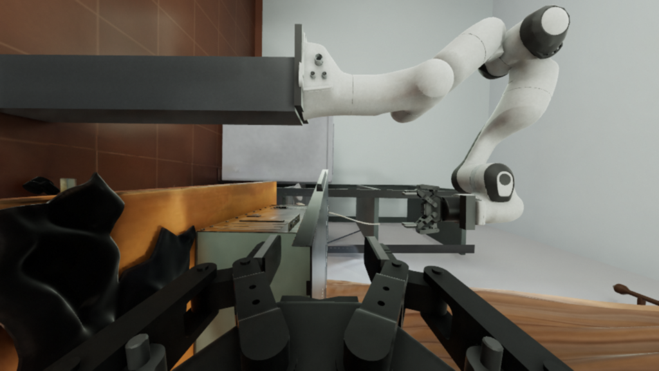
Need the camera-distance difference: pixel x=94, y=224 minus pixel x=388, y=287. 7.6 cm.
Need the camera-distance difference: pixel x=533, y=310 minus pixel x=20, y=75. 13.8 cm.
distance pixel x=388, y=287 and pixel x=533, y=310 96.0 cm.
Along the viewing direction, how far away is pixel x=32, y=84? 53.1 cm.
